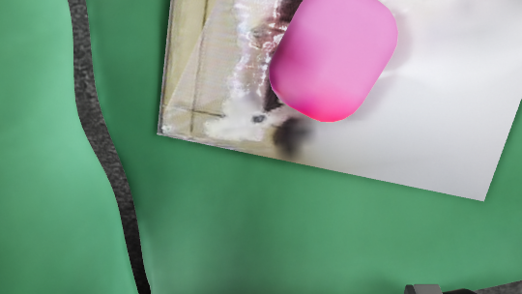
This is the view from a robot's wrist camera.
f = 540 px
The separation between the fingertips and the pink rounded block at <319, 73> measures 30.8 centimetres.
The axial distance from the jaws to the spot at <475, 202> is 28.3 centimetres.
Centering the tool tip on the spot at <475, 202> calls for a sideways translation of 21.7 centimetres right.
